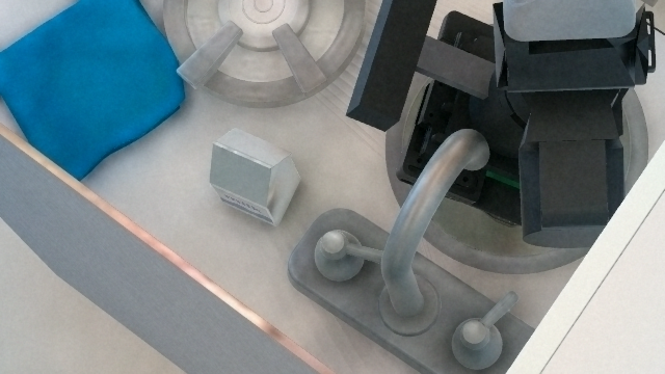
1. Say the depth of the tap handle at (476, 353). Tell me briefly.
The depth of the tap handle at (476, 353) is 1.26 metres.
2. Can you measure the spout at (463, 142) to the milk carton at (251, 162)? Answer in a sentence.
The Euclidean distance from the spout at (463, 142) to the milk carton at (251, 162) measures 0.14 metres.
3. What distance is the spout at (463, 142) from the camera at? Tell me briefly.
The depth at the spout at (463, 142) is 1.18 metres.
4. Order the milk carton at (251, 162) and the surface at (513, 15) by distance to the camera: which is closest? Answer in a sentence.
Checking the milk carton at (251, 162) against the surface at (513, 15), the one with less depth is the surface at (513, 15).
5. From this vantage point, how far off is the surface at (603, 64)? Answer in a sentence.
Looking through the camera, the surface at (603, 64) is about 1.10 metres away.
6. Kindly provide the distance between the tap handle at (476, 353) and the surface at (489, 96). Answer in a sentence.
The direct distance between the tap handle at (476, 353) and the surface at (489, 96) works out to 0.15 metres.
7. Give the 3D distance separating the surface at (317, 232) and the surface at (603, 64). Answer in a sentence.
The vector from the surface at (317, 232) to the surface at (603, 64) has a length of 0.28 metres.
